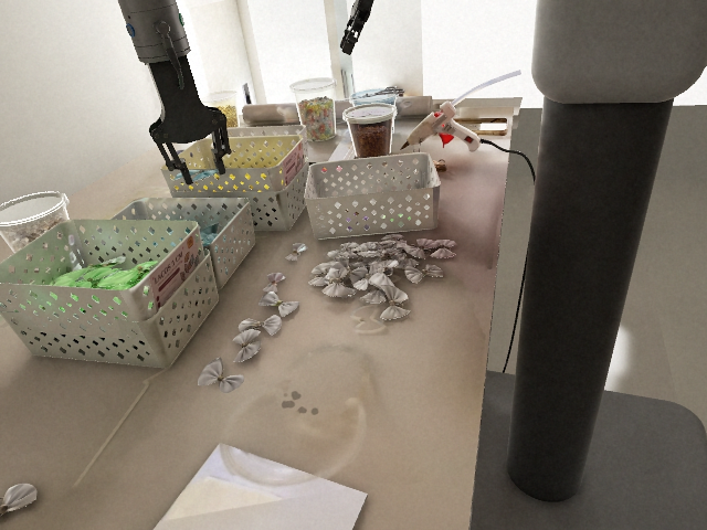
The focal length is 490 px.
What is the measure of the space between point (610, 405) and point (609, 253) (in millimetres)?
567

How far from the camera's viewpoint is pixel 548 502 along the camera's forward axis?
849 millimetres

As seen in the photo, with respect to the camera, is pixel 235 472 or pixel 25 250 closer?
pixel 235 472

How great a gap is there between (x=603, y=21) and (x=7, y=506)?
0.629 meters

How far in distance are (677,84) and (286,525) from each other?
1.626ft

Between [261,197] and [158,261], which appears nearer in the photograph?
[158,261]

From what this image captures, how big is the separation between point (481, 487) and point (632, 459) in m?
0.284

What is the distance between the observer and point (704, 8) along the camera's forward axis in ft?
1.353

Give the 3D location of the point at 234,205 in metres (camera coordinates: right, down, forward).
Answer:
(-0.163, -0.081, 0.676)

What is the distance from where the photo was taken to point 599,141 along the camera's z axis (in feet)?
1.688

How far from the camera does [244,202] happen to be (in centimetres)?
67.1

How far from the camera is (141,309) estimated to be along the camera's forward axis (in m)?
0.450

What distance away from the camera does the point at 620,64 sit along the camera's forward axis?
449 millimetres

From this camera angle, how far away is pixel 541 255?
2.060 feet

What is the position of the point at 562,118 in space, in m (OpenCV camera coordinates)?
(0.225, -0.157, 0.529)

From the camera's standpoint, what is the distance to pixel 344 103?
3.729ft

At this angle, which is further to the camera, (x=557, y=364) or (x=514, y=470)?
(x=514, y=470)
